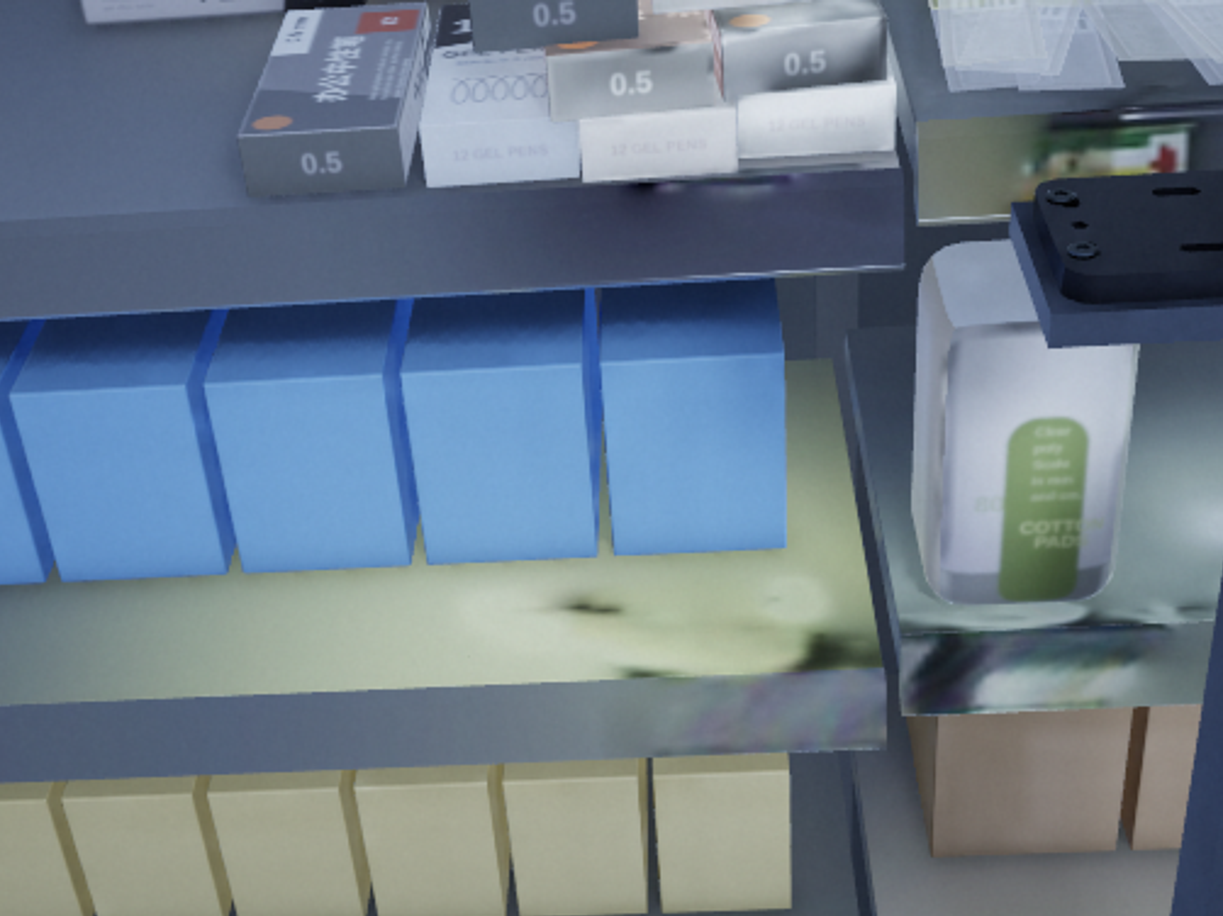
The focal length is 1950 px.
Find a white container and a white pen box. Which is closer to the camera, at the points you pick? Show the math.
White container: pixel (1034, 527), depth ≈ 88.6 cm
White pen box: pixel (649, 140), depth ≈ 78.1 cm
Compare the depths: 78.1 < 88.6
Closer: white pen box
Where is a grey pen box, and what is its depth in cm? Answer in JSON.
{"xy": [359, 110], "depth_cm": 80.0}
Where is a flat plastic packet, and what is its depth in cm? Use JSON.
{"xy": [1153, 28], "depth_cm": 81.1}
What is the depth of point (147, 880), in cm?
116.8
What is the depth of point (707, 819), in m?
1.126
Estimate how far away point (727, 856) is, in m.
1.142
